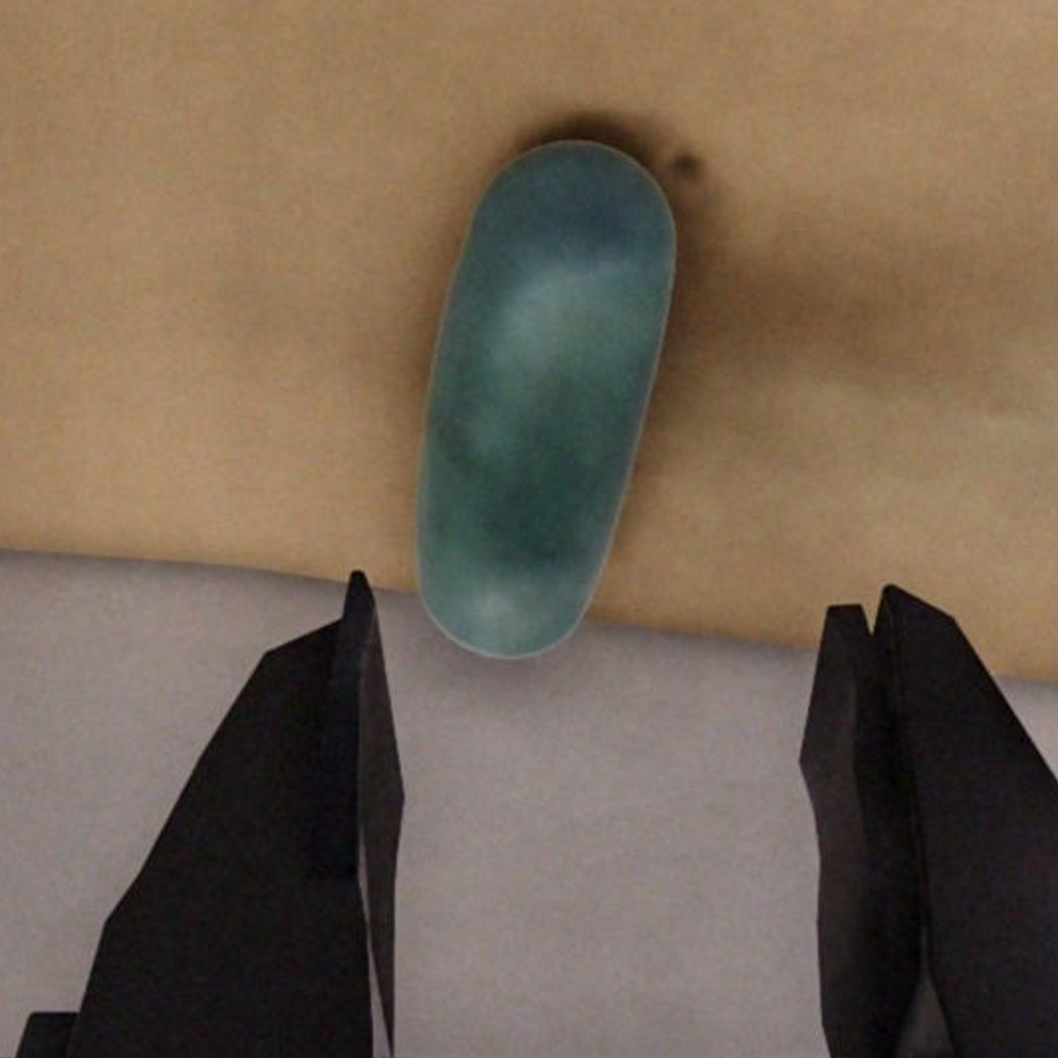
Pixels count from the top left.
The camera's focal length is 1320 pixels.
Prompt: Wider than 5 cm? I mean the teal capsule.
Response: no

Prompt: Depth to the teal capsule, please.
Response: 13.9 cm

